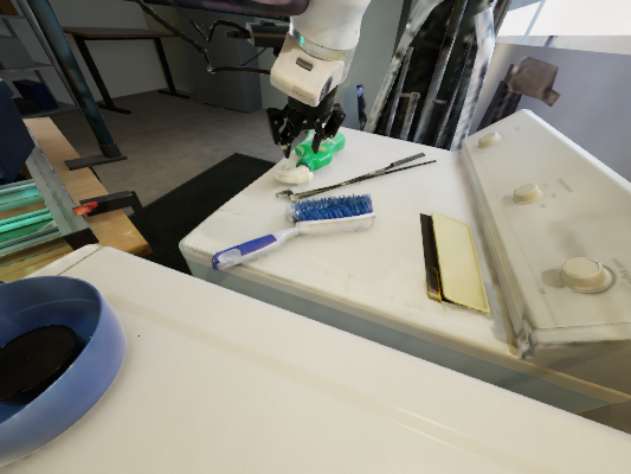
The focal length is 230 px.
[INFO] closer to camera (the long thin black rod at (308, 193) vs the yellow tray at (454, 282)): The yellow tray.
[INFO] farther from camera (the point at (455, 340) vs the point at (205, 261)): The point at (205, 261).
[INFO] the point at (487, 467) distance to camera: 5.9 inches.
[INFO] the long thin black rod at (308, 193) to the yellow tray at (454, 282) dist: 13.3 inches.
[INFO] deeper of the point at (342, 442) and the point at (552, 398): The point at (552, 398).
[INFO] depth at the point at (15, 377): 6.6 inches.
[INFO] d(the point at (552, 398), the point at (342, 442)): 15.0 inches.
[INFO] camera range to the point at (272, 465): 6.0 inches.
